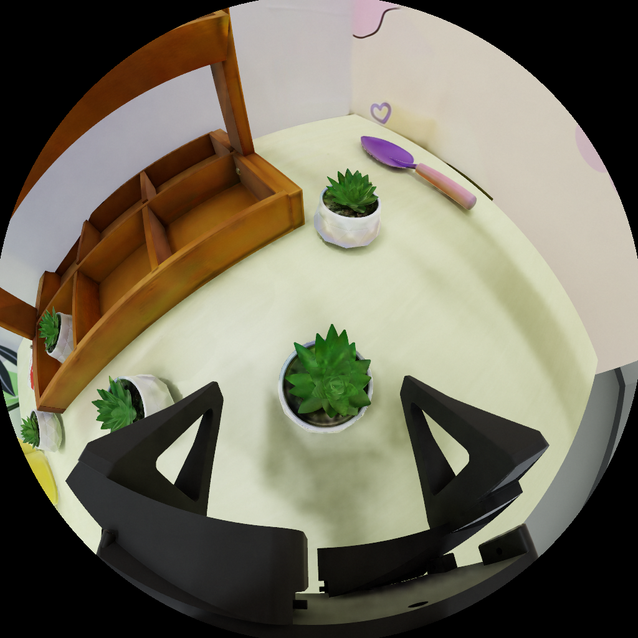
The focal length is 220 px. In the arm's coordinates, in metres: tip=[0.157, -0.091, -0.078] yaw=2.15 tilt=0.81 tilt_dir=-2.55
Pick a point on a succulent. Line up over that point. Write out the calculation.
Succulent: pixel (322, 373)
Spot straight below the gripper: (311, 391)
Error right in the image ≈ 0.007 m
Error up in the image ≈ 0.010 m
Image right, in the arm's axes = (cos(yaw), sin(yaw)) = (cos(2.15), sin(2.15)) = (-0.547, 0.837)
Image up, in the arm's axes = (-sin(yaw), cos(yaw)) = (-0.837, -0.547)
Move = error right · image right + error up · image up = 0.007 · (-0.547, 0.837) + 0.010 · (-0.837, -0.547) = (-0.012, 0.000) m
New position = tip + move = (0.157, -0.091) + (-0.012, 0.000) = (0.145, -0.091) m
Distance to move = √((-0.012)² + 0.000²) = 0.012 m
Lined up already (within 0.02 m)? 0.012 < 0.02, so yes
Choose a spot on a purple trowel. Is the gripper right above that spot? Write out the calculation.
Purple trowel: pixel (388, 152)
Spot straight below the gripper: (311, 391)
Error right in the image ≈ 0.129 m
Error up in the image ≈ 0.336 m
Image right, in the arm's axes = (cos(yaw), sin(yaw)) = (cos(2.15), sin(2.15)) = (-0.547, 0.837)
Image up, in the arm's axes = (-sin(yaw), cos(yaw)) = (-0.837, -0.547)
Move = error right · image right + error up · image up = 0.129 · (-0.547, 0.837) + 0.336 · (-0.837, -0.547) = (-0.352, -0.076) m
New position = tip + move = (0.157, -0.091) + (-0.352, -0.076) = (-0.195, -0.167) m
Distance to move = √((-0.352)² + (-0.076)²) = 0.360 m
Lined up (within 0.02 m)? 0.360 ≥ 0.02, so no
